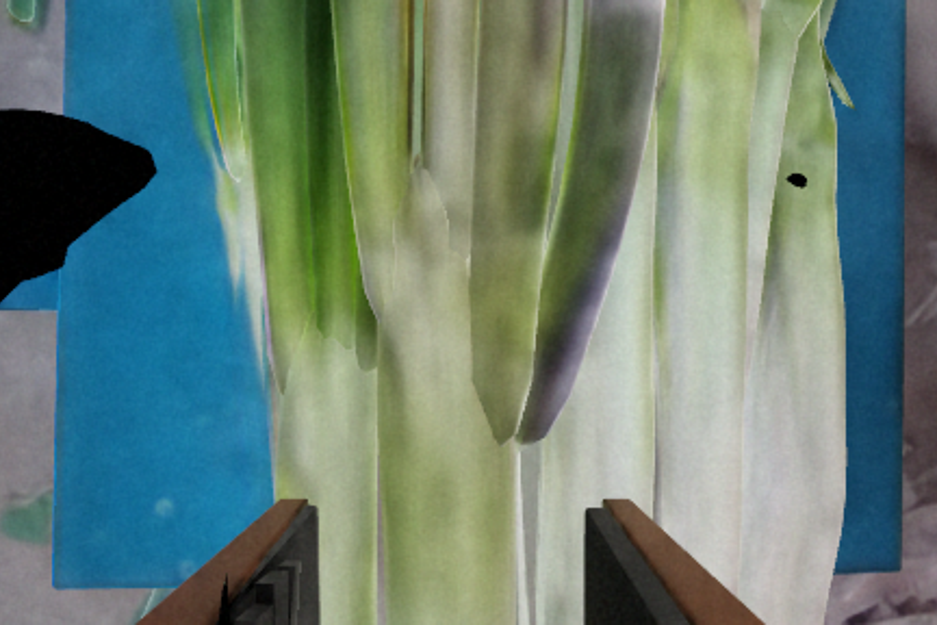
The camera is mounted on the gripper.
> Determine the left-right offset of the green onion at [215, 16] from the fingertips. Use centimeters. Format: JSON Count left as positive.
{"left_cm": 8.9}
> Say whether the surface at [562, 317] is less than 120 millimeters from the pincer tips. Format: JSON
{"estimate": true}
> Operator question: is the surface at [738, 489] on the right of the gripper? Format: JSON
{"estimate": true}
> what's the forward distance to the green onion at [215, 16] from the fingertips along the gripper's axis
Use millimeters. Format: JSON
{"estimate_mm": 108}
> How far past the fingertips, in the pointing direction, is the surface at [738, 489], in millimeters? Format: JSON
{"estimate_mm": 58}
